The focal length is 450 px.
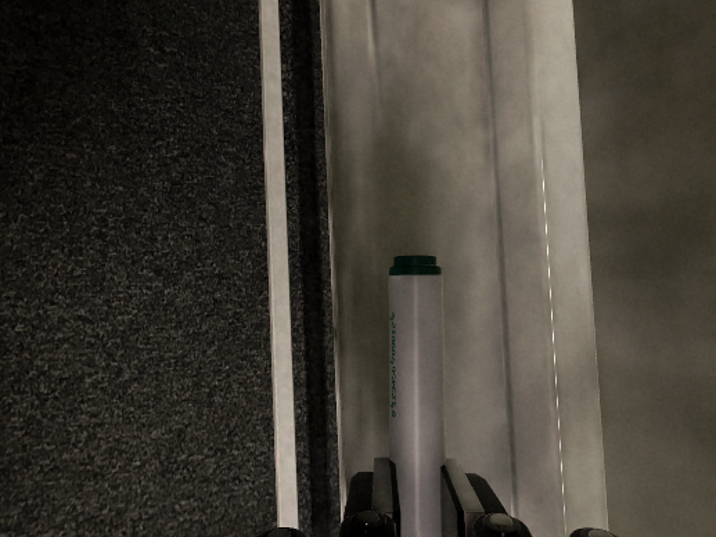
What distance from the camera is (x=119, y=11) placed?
735mm

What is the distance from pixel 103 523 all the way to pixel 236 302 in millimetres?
379

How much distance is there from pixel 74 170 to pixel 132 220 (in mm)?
107

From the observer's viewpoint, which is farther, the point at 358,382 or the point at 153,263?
the point at 153,263

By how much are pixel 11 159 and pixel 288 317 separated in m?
0.473

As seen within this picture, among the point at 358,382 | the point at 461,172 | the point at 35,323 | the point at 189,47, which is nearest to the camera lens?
the point at 358,382

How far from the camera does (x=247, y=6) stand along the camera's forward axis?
815mm

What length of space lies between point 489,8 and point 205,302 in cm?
67.9

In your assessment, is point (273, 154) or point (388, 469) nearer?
point (388, 469)

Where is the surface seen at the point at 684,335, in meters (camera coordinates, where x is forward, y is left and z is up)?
(0.396, -0.296, -0.061)

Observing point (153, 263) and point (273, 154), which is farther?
point (153, 263)

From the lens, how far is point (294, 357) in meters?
0.819

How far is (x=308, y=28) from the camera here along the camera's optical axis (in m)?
0.858

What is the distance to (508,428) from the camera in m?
0.180

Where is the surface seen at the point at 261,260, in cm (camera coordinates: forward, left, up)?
(80.4, 17.0, 1.4)

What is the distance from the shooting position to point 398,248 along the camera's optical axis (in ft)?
0.544

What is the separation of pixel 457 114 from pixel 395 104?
0.029m

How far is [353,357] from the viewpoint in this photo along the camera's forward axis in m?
0.156

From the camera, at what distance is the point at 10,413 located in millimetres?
659

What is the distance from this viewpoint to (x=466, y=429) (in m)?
0.174

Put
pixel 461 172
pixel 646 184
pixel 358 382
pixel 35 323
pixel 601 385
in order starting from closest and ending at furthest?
pixel 358 382, pixel 461 172, pixel 646 184, pixel 601 385, pixel 35 323

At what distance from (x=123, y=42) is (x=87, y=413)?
585 millimetres

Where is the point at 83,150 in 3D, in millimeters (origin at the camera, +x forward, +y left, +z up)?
(708, 421, 183)
